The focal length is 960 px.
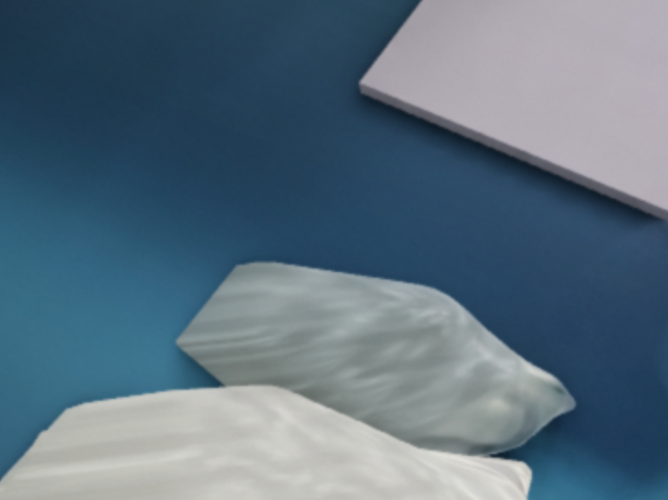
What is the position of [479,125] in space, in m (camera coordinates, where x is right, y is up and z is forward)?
(0.127, 0.107, 0.839)

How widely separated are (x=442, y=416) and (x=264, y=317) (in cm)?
15.8

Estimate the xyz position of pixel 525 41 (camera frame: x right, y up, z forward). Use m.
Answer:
(0.175, 0.189, 0.882)

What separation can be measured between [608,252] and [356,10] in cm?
35.5

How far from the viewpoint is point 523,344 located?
29.16 inches

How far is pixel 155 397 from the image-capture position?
68.0 cm

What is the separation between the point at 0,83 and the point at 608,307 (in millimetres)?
613

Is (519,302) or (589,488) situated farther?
(519,302)

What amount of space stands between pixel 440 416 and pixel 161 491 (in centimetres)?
19.7

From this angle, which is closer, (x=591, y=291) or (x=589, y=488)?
(x=589, y=488)

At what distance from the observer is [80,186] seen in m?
0.878

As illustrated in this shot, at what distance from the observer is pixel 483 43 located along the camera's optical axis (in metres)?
0.887

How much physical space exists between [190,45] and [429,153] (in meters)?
0.271

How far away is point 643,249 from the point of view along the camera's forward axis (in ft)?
2.530

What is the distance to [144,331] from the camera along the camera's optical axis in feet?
2.593

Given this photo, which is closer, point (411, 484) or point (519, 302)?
point (411, 484)

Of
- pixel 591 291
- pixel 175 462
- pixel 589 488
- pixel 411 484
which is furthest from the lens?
pixel 591 291

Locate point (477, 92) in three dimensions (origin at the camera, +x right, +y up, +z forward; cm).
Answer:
(12.8, 13.9, 85.8)

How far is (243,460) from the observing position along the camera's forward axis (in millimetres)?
583

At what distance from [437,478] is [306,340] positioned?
0.169m

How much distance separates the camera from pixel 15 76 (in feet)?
3.146

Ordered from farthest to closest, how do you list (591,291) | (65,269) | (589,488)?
(65,269) → (591,291) → (589,488)

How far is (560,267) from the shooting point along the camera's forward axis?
772mm
